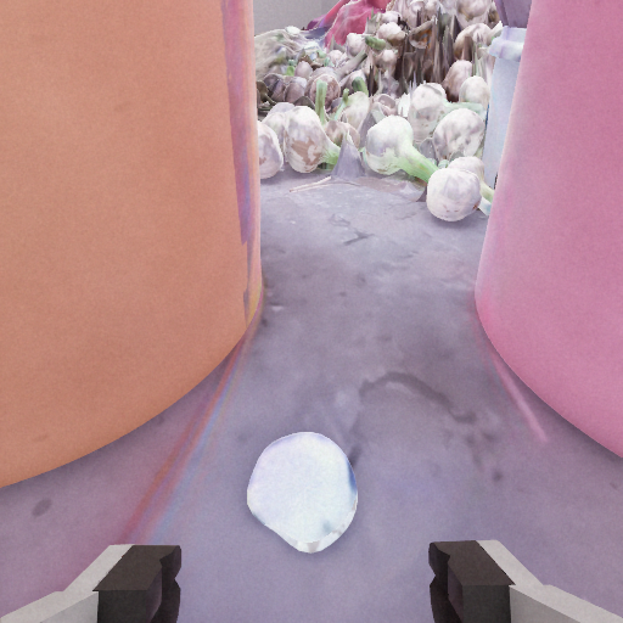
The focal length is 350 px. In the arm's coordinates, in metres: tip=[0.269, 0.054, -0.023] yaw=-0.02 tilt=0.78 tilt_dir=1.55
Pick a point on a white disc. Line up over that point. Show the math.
White disc: pixel (306, 500)
Spot straight below the gripper: (305, 612)
Error right in the picture ≈ -0.001 m
Error up in the picture ≈ 0.030 m
Picture right, in the arm's axes = (cos(yaw), sin(yaw)) = (cos(-0.02), sin(-0.02)) = (1.000, -0.020)
Picture up, in the arm's axes = (-sin(yaw), cos(yaw)) = (0.020, 1.000)
Move = error right × picture right + error up × picture up = -0.001 × (1.000, -0.020) + 0.030 × (0.020, 1.000) = (0.000, 0.030) m
Target = tip + move = (0.269, 0.054) + (0.000, 0.030) = (0.269, 0.084) m
Length of the move = √(0.000² + 0.030²) = 0.030 m
Lined up to begin with (within 0.02 m)? 0.030 ≥ 0.02, so no
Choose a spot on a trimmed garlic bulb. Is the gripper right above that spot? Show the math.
Trimmed garlic bulb: pixel (456, 198)
Spot straight below the gripper: (305, 612)
Error right in the picture ≈ 0.129 m
Error up in the picture ≈ 0.265 m
Picture right, in the arm's axes = (cos(yaw), sin(yaw)) = (cos(-0.02), sin(-0.02)) = (1.000, -0.020)
Picture up, in the arm's axes = (-sin(yaw), cos(yaw)) = (0.020, 1.000)
Move = error right × picture right + error up × picture up = 0.129 × (1.000, -0.020) + 0.265 × (0.020, 1.000) = (0.134, 0.262) m
Target = tip + move = (0.269, 0.054) + (0.134, 0.262) = (0.403, 0.316) m
Length of the move = √(0.134² + 0.262²) = 0.294 m
Lined up (within 0.02 m)? 0.294 ≥ 0.02, so no
